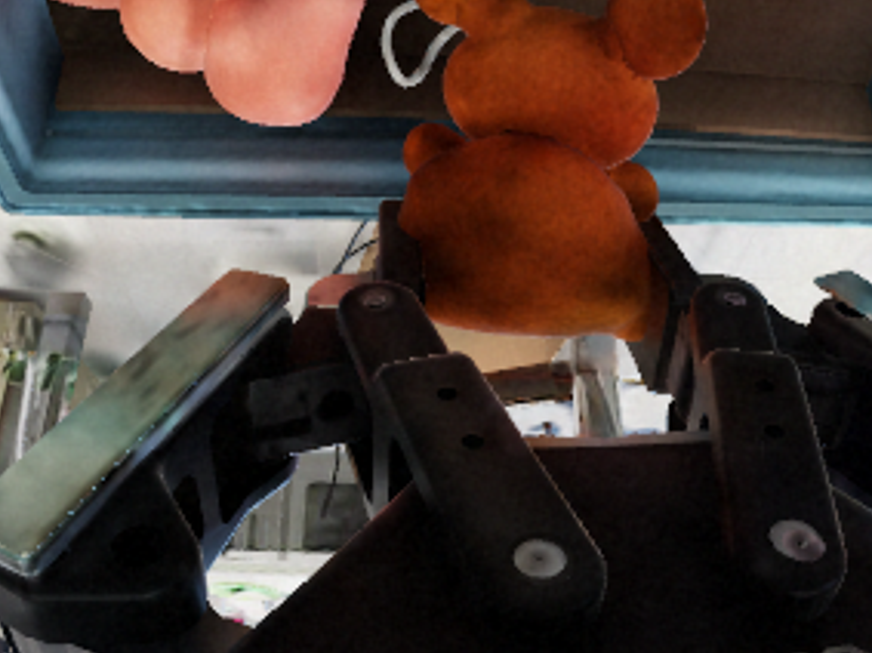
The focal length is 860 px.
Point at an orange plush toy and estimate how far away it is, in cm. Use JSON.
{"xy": [553, 140], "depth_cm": 14.1}
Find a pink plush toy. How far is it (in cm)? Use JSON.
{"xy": [195, 10], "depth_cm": 18.3}
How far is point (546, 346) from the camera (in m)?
1.47
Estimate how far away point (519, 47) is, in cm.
14.1
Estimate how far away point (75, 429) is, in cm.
8.7
